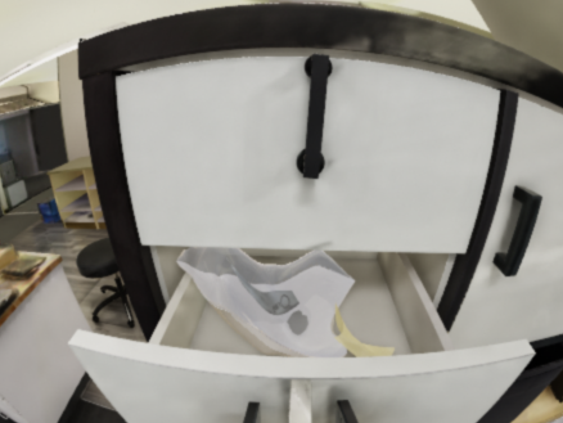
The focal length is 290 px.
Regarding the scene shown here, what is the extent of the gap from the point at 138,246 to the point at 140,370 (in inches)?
5.71

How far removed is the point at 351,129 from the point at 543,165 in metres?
0.207

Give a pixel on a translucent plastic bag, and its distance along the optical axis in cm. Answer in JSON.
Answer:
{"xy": [314, 293], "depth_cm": 36.8}

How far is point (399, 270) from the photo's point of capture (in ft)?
1.201

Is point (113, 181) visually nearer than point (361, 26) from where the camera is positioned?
No

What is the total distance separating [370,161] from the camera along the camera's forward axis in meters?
0.221

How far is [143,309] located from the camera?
11.72 inches

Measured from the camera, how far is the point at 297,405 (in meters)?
0.121

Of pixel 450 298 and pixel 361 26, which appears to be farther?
pixel 450 298

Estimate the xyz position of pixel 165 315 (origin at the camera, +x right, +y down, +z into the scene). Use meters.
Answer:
(-0.121, 0.104, 0.265)

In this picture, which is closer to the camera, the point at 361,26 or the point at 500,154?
the point at 361,26

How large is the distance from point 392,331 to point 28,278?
1647 mm

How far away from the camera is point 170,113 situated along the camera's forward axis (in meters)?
0.214

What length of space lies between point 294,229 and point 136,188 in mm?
149

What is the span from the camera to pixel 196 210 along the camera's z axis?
0.247m

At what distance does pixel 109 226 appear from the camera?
0.256 meters

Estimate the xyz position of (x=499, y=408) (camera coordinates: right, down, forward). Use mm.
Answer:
(402, 346, 325)

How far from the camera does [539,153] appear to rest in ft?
0.650
